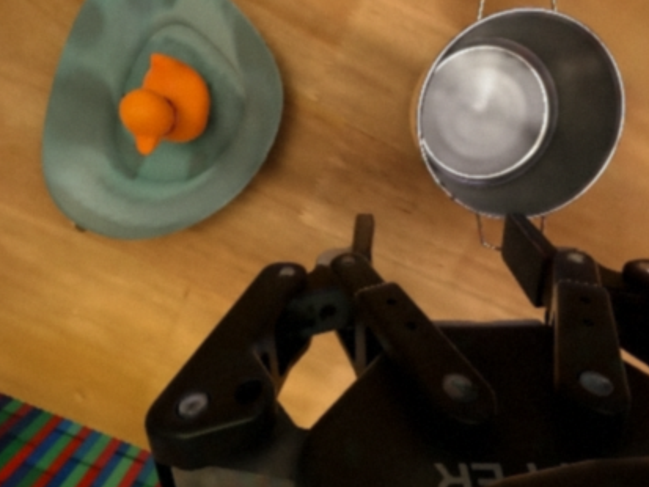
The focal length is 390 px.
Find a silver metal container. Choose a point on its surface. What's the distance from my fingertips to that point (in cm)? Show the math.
Where the fingertips would meet: pixel (436, 229), depth ≈ 17.2 cm
Silver metal container: pixel (563, 115), depth ≈ 23.1 cm
Ahead = object depth - fingertip depth = 23.1 - 17.2 = 5.9 cm
Right of the fingertips ≈ 8.4 cm
Down from the fingertips ≈ -6.1 cm
Distance = sqrt(ahead^2 + right^2 + down^2) = sqrt(5.9^2 + 8.4^2 + (-6.1)^2) = 11.9 cm
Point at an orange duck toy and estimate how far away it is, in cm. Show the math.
Location: (179, 106)
Edge pixels: (138, 150), (193, 69)
Span in the image = sqrt((193 - 138)^2 + (150 - 69)^2) = 98 px
True span ≈ 5.6 cm
Distance from the camera = focal length * true span / span in the image = 390 * 5.6 / 98 = 22.3 cm
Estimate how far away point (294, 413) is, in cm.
29.6
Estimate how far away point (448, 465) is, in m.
0.064
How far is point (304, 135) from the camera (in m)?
0.249
